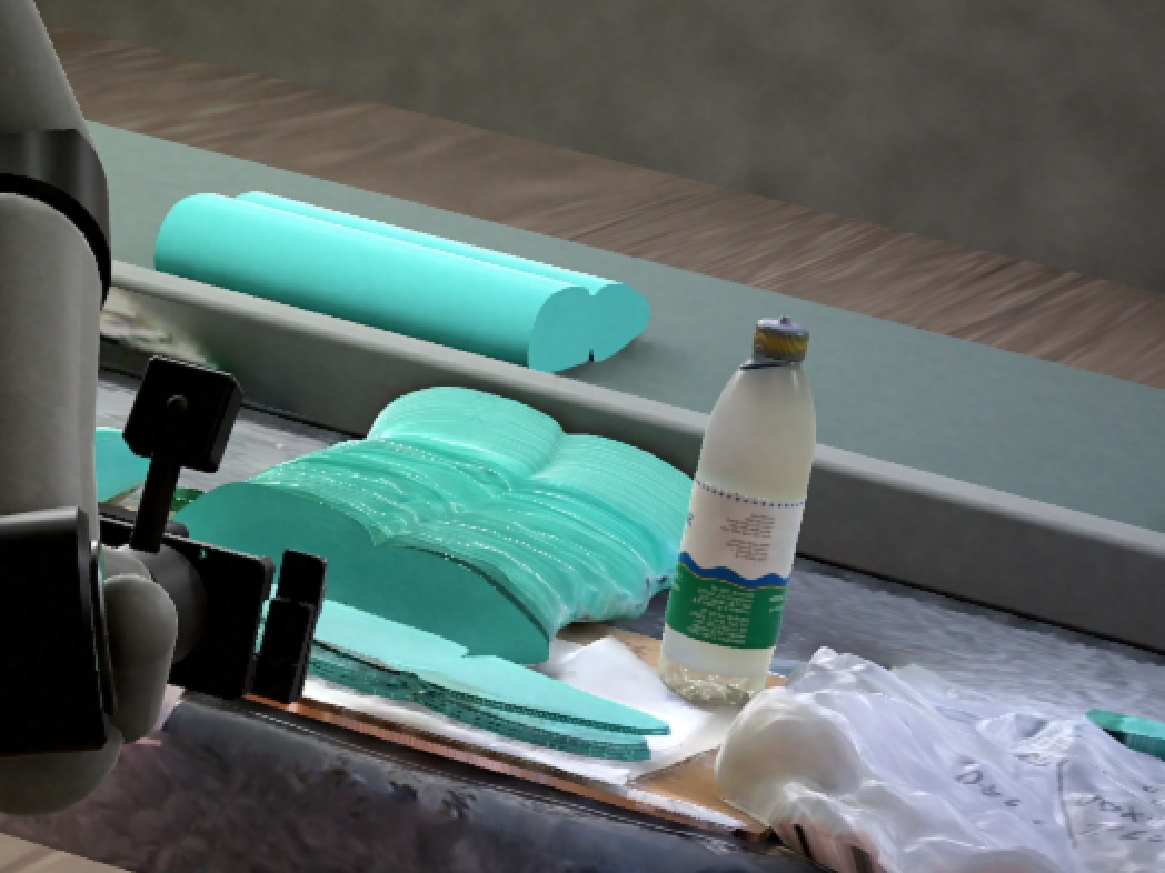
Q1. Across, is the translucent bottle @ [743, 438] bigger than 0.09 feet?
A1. Yep

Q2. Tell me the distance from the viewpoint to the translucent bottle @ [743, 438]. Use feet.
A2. 9.1 feet

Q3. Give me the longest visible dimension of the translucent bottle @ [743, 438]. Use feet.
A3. 0.7 feet

